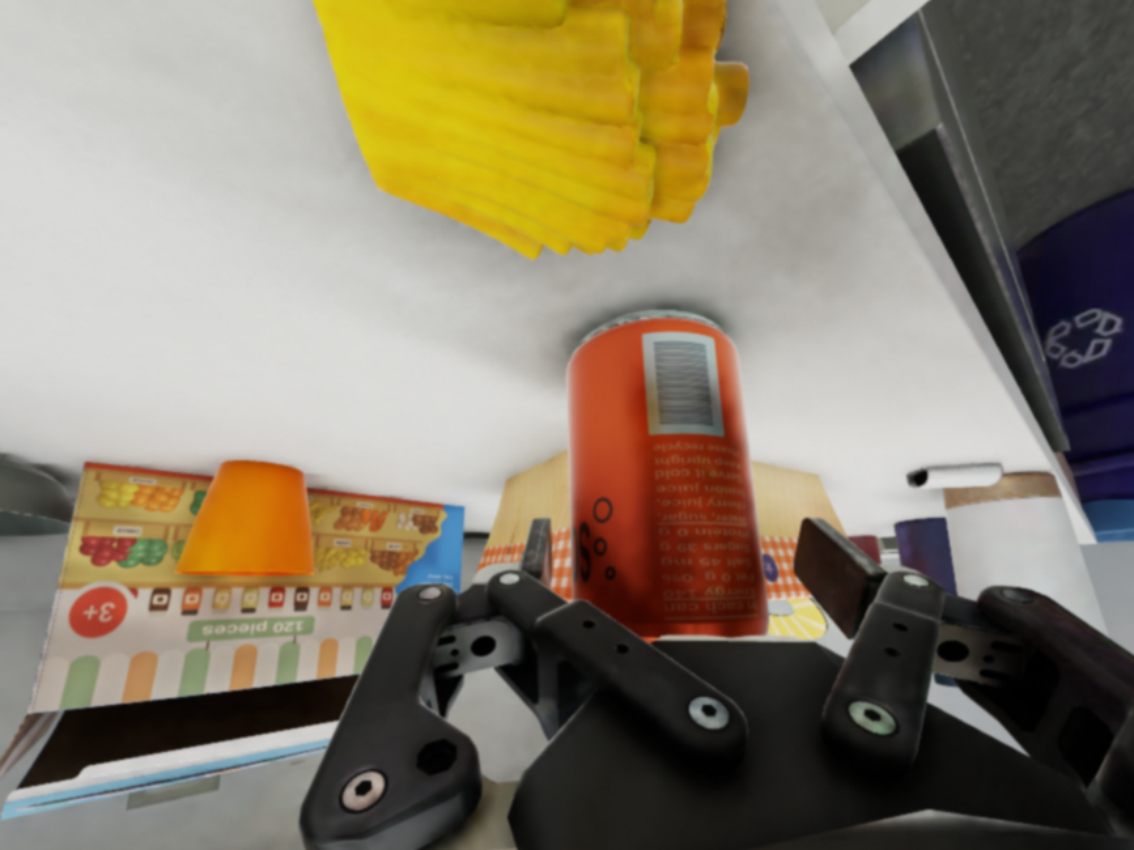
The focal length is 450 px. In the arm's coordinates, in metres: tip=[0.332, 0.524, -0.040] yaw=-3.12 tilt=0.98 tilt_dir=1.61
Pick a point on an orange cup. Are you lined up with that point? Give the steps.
Orange cup: at (232, 525)
Going straight down, the gripper lands at: (658, 402)
Error right in the image ≈ -0.258 m
Error up in the image ≈ -0.116 m
Image right, in the arm's axes = (cos(yaw), sin(yaw)) = (cos(-3.12), sin(-3.12)) = (-1.000, -0.022)
Image up, in the arm's axes = (-sin(yaw), cos(yaw)) = (0.022, -1.000)
Move = error right * image right + error up * image up = -0.258 * (-1.000, -0.022) + (-0.116) * (0.022, -1.000) = (0.255, 0.122) m
Target = tip + move = (0.332, 0.524) + (0.255, 0.122) = (0.587, 0.646) m
Length of the move = sqrt(0.255^2 + 0.122^2) = 0.283 m
Lined up (within 0.02 m)? 0.283 >= 0.02, so no
